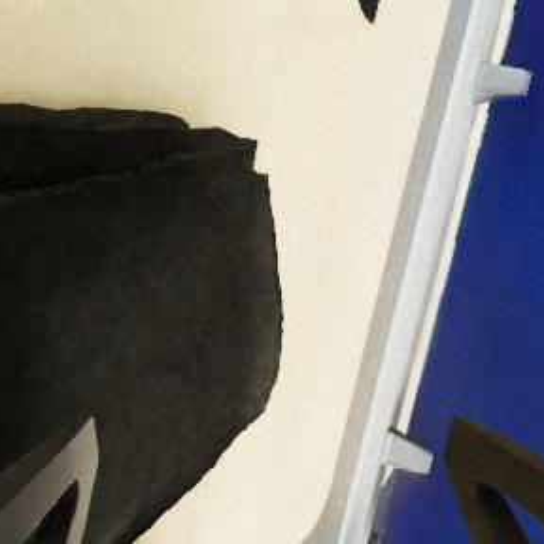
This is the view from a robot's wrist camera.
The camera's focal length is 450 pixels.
Query: How far does the hand have to reach forward to get level with the surface at 10,63?
Result: 0.073 meters
Query: Do you need to move left to be aligned with the surface at 10,63? True or false?
Result: true
Query: To grab the surface at 197,12, do I steer left or right?
Result: left
